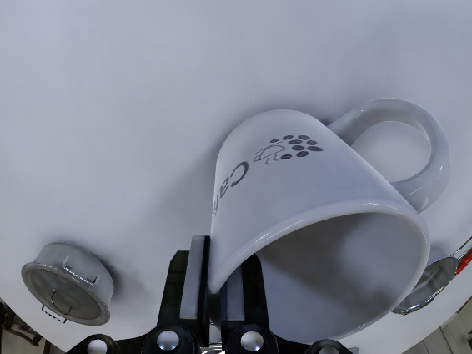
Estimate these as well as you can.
The separation between the fingertips and the silver lid at (70, 297) measures 18.3 cm.
To line up with the silver pan at (435, 279), the gripper must shift right.
Moving straight along its axis, the tool tip reaches the level of the silver pan at (435, 279) after 6.4 cm.
